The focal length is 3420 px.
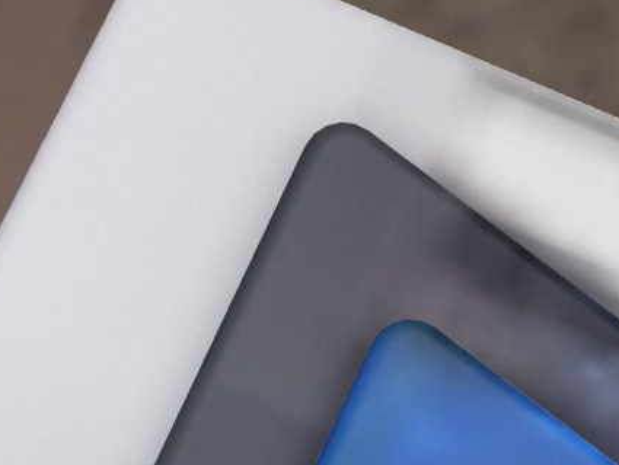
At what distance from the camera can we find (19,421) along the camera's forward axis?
65.0cm

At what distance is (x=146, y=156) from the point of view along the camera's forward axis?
2.178 feet

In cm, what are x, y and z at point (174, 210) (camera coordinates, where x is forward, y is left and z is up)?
(66.1, 2.6, 0.4)

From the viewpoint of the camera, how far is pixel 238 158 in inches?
26.11

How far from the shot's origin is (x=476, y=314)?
0.639m

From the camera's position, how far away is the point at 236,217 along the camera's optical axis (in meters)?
0.660

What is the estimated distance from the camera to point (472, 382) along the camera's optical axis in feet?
2.056

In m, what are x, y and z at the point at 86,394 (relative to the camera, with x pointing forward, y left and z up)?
(0.651, 0.042, -0.031)

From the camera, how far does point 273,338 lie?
2.095 ft

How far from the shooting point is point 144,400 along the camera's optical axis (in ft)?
2.134

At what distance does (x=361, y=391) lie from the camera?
2.057ft

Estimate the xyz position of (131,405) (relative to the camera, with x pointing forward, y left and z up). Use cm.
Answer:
(65.0, 3.4, -3.3)

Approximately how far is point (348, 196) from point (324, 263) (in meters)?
0.014
